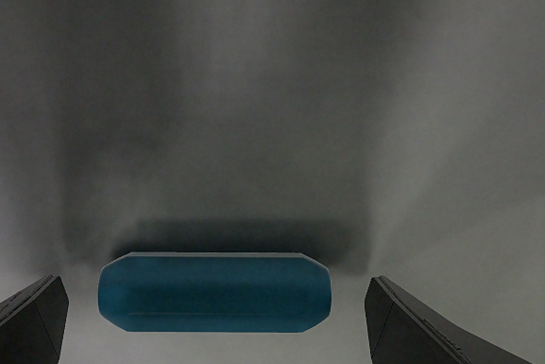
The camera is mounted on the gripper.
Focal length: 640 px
<question>Any idea how wide the blue stick at column 259, row 291 is?</question>
<answer>1.8 centimetres</answer>
<question>Give me the longest visible dimension of the blue stick at column 259, row 291.</question>
<answer>5.1 centimetres</answer>
